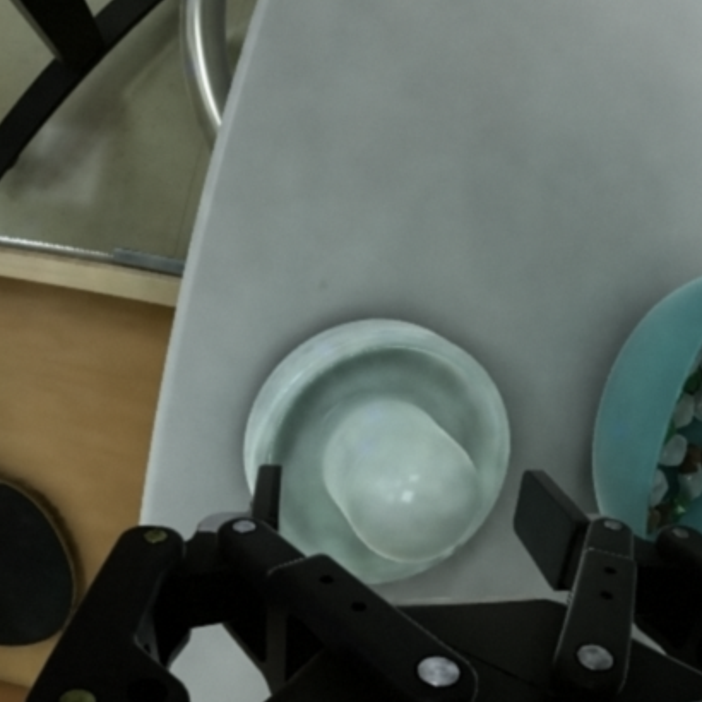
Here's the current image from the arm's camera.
Depth estimate for the curved metal tube at pixel x=202, y=19, please.

23.3 centimeters

I'm checking: pixel x=288, y=156 further than 13 centimeters from the camera?

yes

How far is pixel x=394, y=365 located from pixel x=368, y=153?

7.9 centimeters

the depth at pixel x=672, y=9?

21.3 centimeters

